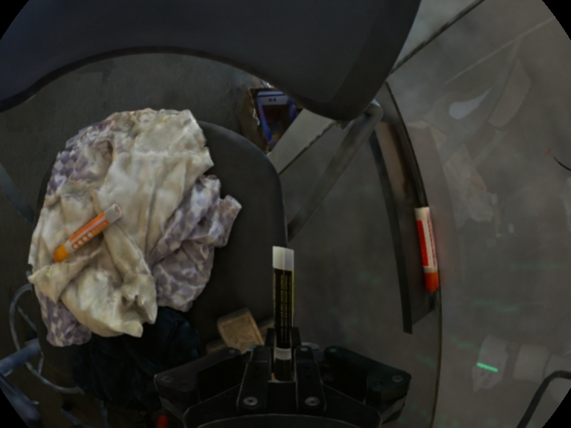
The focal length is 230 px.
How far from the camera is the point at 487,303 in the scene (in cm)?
20.7

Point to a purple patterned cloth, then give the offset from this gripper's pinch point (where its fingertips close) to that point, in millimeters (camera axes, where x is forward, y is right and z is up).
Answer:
[215, 216], offset (157, -100, 99)

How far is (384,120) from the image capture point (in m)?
0.346

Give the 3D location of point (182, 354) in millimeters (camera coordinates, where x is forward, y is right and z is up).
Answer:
(251, -140, -190)

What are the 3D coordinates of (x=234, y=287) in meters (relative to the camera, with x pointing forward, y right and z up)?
(0.337, -0.079, -0.113)

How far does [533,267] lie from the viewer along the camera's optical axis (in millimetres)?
147

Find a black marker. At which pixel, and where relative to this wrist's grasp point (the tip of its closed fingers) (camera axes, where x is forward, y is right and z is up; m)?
[282, 299], offset (-0.006, 0.000, 0.038)

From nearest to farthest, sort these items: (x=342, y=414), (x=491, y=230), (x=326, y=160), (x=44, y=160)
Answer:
(x=342, y=414) < (x=491, y=230) < (x=326, y=160) < (x=44, y=160)

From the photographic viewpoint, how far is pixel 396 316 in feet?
1.236

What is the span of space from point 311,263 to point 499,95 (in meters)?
0.632

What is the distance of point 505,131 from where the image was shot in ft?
0.544

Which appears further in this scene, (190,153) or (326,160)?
(326,160)

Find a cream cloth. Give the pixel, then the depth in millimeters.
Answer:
(134, 150), 283 millimeters

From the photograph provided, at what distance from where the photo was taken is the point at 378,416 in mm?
64

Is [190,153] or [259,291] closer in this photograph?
[190,153]

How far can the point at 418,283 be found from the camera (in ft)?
0.945

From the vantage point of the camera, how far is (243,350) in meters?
0.272

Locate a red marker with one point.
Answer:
(424, 238)

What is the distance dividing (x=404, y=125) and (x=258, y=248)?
0.999 feet

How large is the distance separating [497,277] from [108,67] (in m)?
1.870
